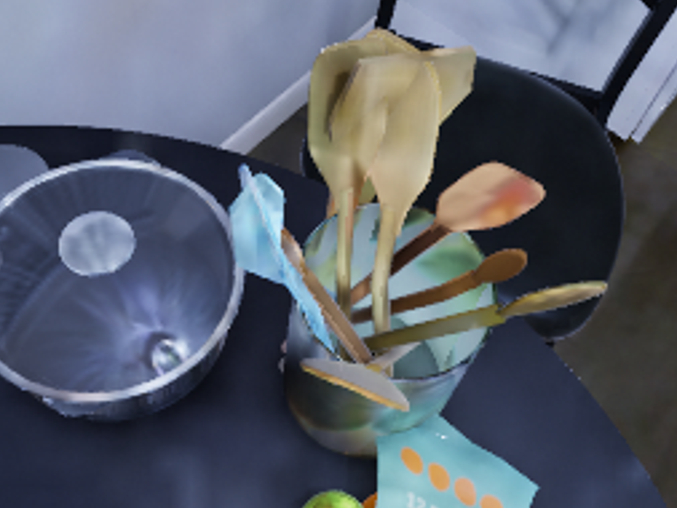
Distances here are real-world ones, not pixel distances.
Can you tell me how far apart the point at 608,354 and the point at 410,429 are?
41.46 inches

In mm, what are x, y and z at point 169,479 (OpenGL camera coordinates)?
(-126, -169, -604)

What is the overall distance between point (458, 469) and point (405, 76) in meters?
0.27

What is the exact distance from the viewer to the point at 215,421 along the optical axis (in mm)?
631

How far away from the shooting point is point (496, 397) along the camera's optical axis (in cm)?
66.8

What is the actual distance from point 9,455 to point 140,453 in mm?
96

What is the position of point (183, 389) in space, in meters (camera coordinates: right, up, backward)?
(-0.117, -0.102, -0.612)

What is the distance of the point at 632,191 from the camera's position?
1742 millimetres

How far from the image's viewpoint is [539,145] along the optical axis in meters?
1.17

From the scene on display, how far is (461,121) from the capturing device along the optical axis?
117.5cm

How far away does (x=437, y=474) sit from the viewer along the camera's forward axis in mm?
567

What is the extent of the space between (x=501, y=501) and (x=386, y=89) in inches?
11.49

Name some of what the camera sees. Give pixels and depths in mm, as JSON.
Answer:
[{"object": "light tan utensil", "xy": [357, 159], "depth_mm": 525}, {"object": "small wooden spoon", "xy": [509, 258], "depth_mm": 508}, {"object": "wooden turner", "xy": [421, 105], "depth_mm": 500}, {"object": "cooking utensil", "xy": [515, 191], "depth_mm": 516}, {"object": "chair", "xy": [565, 121], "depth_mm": 1196}, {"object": "round cookware", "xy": [108, 311], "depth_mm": 555}]

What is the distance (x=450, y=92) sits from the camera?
1.729 ft

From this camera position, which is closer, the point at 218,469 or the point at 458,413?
the point at 218,469

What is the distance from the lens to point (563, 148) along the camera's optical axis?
1168mm
